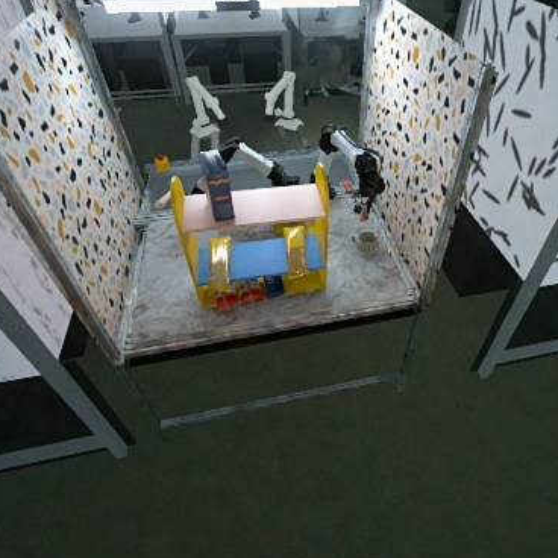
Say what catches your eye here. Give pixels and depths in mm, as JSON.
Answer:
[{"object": "shelf", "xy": [308, 203], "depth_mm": 1433}, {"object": "dark blue box", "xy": [216, 167], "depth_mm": 1272}, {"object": "yellow pasta bag", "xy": [222, 253], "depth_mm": 1624}]

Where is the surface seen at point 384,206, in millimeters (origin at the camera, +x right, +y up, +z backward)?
(544, 370, -1991)

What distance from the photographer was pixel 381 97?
71.14 inches

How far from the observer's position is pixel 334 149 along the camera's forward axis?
1809 mm

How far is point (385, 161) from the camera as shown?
188.0 centimetres

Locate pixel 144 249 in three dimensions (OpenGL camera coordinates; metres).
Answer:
(-0.607, 0.141, -1.928)

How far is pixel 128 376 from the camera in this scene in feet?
5.469

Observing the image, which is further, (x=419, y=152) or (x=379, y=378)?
(x=379, y=378)

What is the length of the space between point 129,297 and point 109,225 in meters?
0.317

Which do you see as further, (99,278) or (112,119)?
(112,119)

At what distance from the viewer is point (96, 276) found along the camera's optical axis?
1560mm

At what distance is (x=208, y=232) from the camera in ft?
6.495

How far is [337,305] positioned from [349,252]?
1.037 ft

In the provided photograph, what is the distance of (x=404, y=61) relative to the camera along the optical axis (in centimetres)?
150.5

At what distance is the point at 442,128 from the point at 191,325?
1.174 metres

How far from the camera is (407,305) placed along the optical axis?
1.618 m

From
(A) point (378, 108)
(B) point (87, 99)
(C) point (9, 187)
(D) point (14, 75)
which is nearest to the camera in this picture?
(C) point (9, 187)

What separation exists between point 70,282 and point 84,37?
110.1 cm
